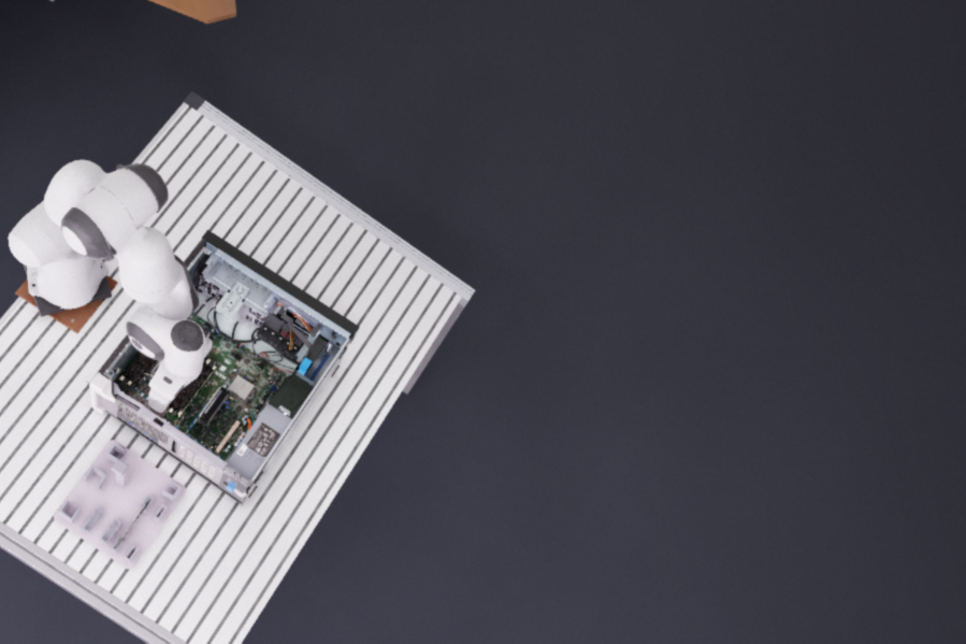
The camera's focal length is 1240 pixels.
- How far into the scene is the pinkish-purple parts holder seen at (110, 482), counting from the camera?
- 2.81 meters
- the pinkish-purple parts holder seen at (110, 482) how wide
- 0.21 meters
